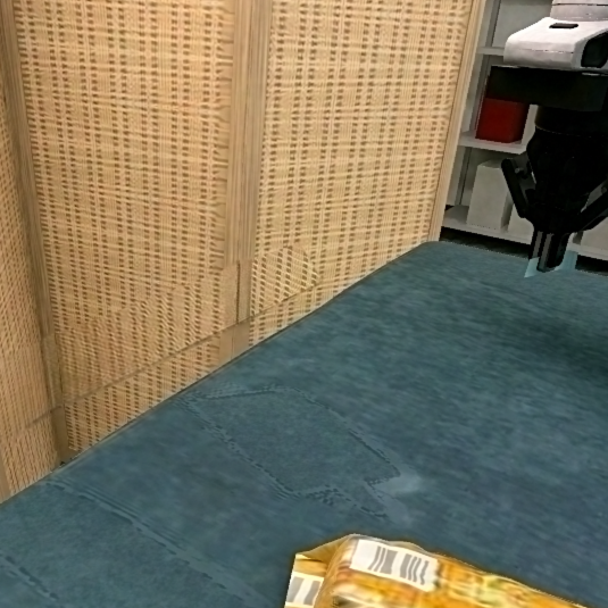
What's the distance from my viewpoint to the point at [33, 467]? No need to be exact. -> 131 centimetres.
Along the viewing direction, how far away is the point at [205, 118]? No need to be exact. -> 118 centimetres.
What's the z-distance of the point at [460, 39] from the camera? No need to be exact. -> 135 centimetres.
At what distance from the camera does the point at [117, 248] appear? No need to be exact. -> 133 centimetres.
